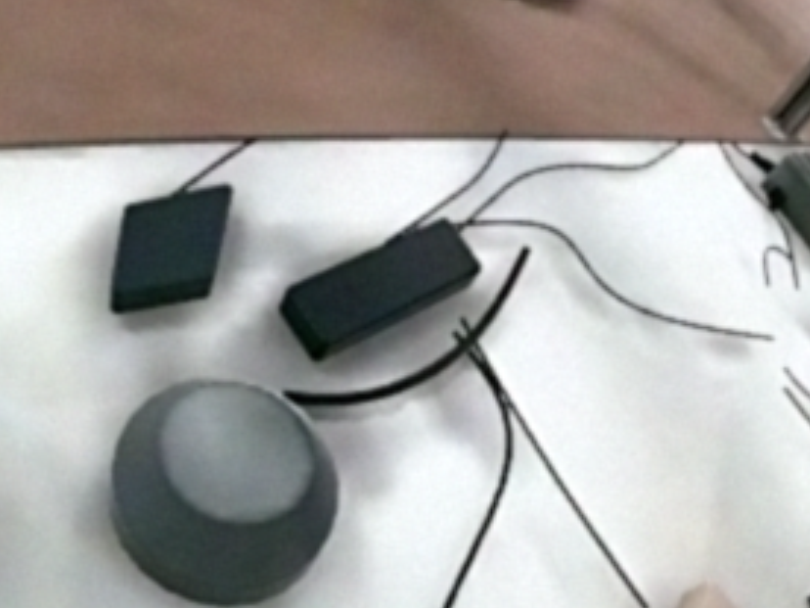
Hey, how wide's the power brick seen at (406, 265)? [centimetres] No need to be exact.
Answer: approximately 5 centimetres
